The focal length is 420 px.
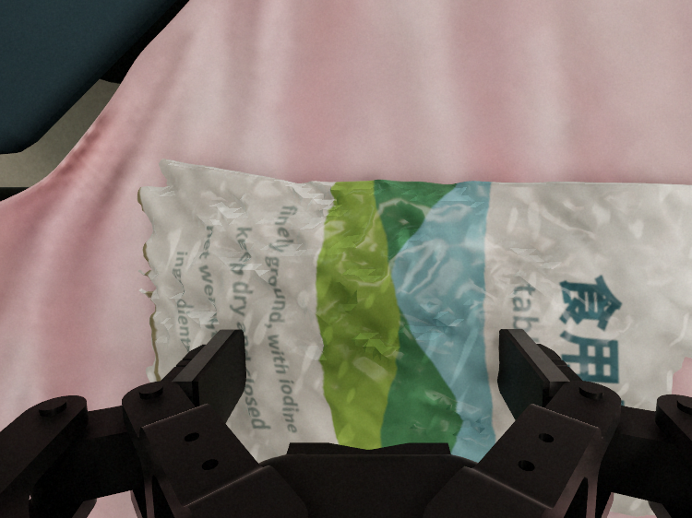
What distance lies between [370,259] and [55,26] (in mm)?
633

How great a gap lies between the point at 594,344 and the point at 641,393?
0.094 ft

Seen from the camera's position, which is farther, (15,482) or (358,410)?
(358,410)

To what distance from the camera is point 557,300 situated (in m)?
0.139

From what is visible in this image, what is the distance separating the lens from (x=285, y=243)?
14.9 centimetres

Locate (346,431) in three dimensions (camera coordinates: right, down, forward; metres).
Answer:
(0.001, 0.059, 0.152)

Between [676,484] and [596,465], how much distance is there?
2.5 centimetres

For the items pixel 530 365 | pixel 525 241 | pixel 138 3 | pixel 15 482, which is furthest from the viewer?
pixel 138 3

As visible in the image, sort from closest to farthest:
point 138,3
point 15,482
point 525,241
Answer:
point 15,482 < point 525,241 < point 138,3

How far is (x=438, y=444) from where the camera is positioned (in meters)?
0.085

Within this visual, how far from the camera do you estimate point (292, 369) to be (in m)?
0.148

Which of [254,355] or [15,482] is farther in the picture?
[254,355]

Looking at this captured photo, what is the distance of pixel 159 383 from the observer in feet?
0.343

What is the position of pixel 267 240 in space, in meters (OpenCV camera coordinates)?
(-0.027, -0.007, 0.147)

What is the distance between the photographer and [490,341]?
0.140 m

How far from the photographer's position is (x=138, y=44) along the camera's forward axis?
2.763 feet

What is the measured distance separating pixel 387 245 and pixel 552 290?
0.057m

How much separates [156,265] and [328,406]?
0.081m

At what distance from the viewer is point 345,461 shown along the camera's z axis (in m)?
0.080

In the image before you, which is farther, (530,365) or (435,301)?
(435,301)

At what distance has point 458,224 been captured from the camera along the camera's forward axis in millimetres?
142

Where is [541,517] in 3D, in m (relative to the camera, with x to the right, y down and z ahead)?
(0.025, 0.033, 0.056)
